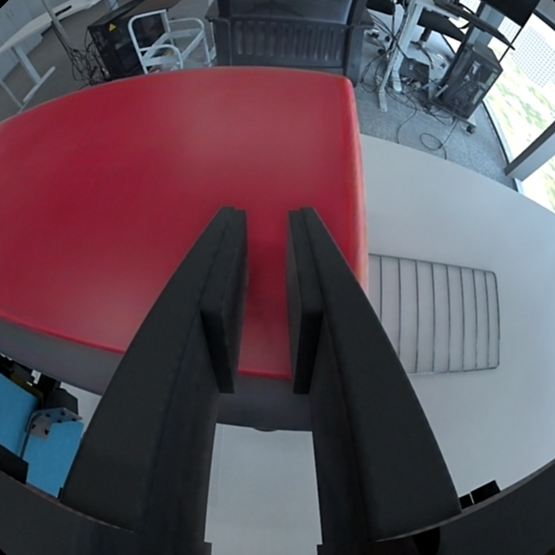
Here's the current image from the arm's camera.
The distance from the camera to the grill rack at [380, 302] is 12 inches.
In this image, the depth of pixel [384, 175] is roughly 13 inches.
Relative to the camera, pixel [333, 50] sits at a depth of 26 inches.
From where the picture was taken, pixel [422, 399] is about 10 inches away.
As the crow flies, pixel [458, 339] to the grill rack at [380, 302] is 5 inches.
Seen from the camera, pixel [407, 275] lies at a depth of 12 inches.
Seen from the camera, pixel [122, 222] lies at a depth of 4 inches.
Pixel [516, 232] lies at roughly 13 inches from the camera.
